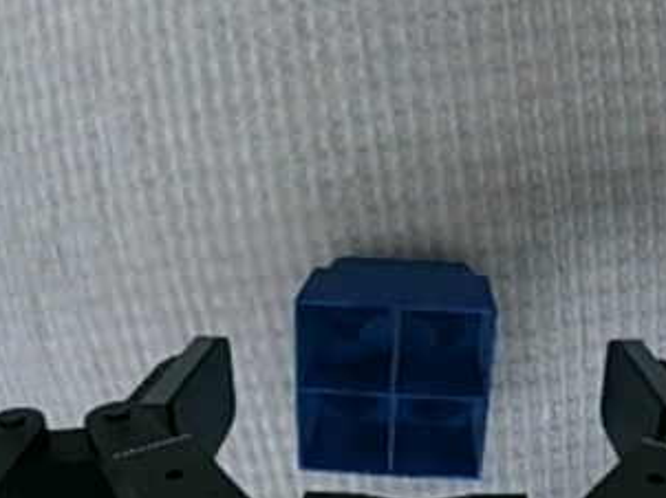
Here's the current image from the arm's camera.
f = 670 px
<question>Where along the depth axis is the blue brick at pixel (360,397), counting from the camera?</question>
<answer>0.262 m</answer>
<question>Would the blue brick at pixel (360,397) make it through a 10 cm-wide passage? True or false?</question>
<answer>true</answer>
